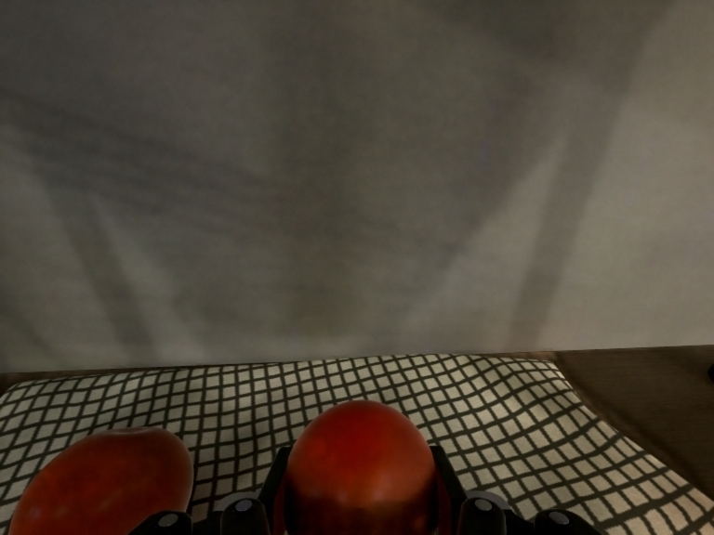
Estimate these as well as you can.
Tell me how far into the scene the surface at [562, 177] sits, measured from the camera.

Looking through the camera, the surface at [562, 177] is about 28.1 cm away.

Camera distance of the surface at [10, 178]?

The camera is separated from the surface at [10, 178] by 26.6 cm.

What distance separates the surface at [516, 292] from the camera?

The surface at [516, 292] appears at a camera distance of 34.2 cm.

